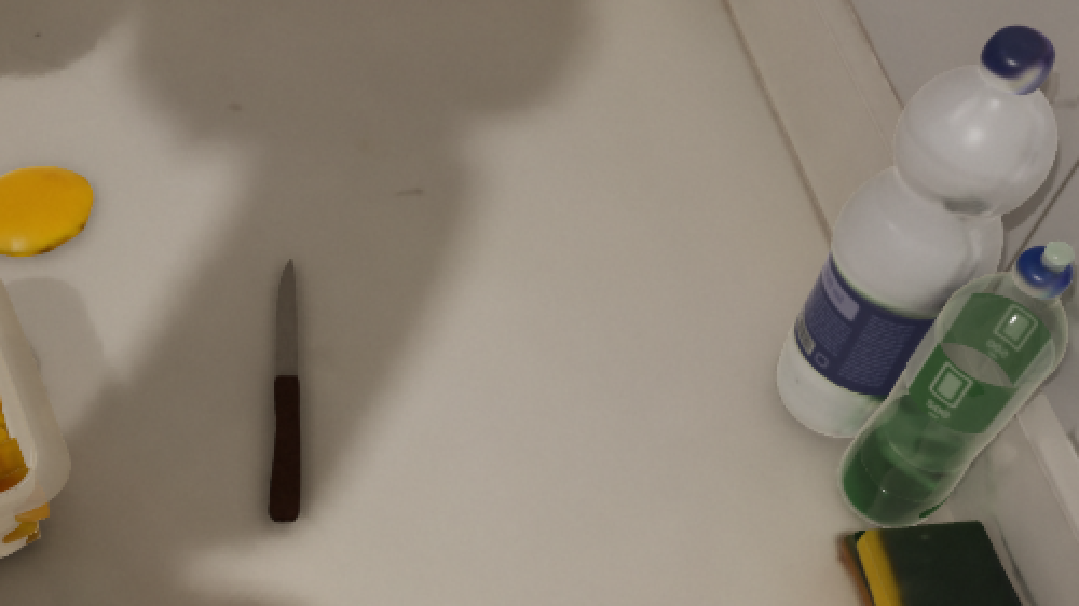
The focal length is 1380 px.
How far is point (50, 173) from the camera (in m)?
0.920
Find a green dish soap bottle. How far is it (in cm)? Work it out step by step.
Pixel: (965, 404)
Edge pixels: (906, 362), (994, 435)
Apparent size = sqrt((994 - 906)^2 + (435 - 362)^2) = 114 px
Real size: about 5.9 cm
Distance = focal length * real size / apparent size = 1380 * 5.9 / 114 = 71.4 cm
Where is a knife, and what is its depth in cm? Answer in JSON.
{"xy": [279, 512], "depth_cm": 79.3}
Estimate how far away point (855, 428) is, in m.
0.839
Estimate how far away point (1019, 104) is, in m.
0.666
